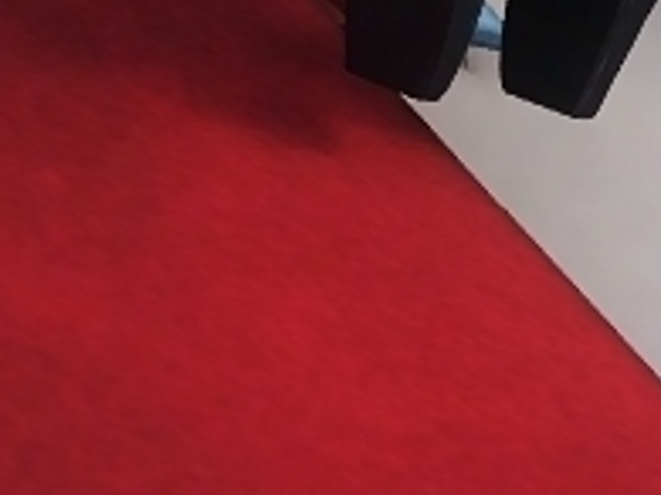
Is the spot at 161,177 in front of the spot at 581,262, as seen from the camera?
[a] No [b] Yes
b
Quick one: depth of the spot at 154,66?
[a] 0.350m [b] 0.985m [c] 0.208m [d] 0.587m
a
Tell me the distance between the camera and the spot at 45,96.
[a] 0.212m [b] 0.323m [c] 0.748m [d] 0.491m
b
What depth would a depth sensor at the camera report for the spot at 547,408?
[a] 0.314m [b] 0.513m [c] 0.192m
a
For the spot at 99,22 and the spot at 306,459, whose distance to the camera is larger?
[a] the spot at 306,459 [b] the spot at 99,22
b
